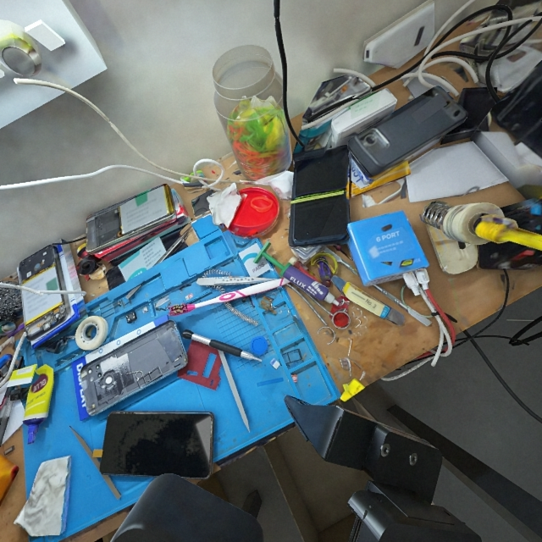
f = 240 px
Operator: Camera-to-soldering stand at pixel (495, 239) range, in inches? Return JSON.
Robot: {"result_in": 9.3}
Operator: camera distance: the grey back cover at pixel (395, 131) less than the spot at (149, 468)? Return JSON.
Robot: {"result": false}
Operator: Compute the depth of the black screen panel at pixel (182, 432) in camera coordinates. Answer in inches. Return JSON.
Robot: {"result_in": 13.1}
